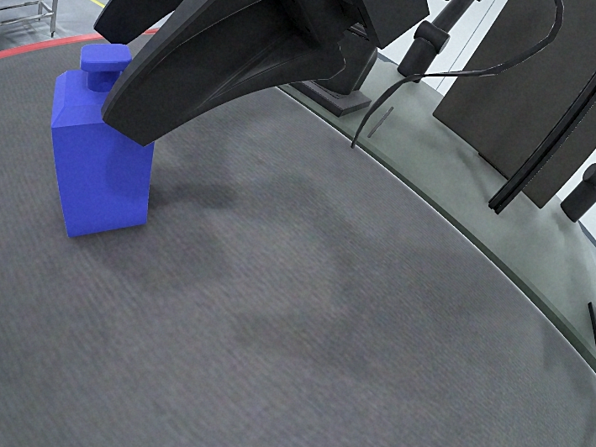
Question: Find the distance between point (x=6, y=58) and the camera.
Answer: 20.6 centimetres

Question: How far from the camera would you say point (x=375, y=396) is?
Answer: 15.1 centimetres

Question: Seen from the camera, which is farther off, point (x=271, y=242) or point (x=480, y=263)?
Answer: point (x=480, y=263)

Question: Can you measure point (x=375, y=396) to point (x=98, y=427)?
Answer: 13.4 centimetres

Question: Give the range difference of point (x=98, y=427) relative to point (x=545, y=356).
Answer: -13.7 centimetres

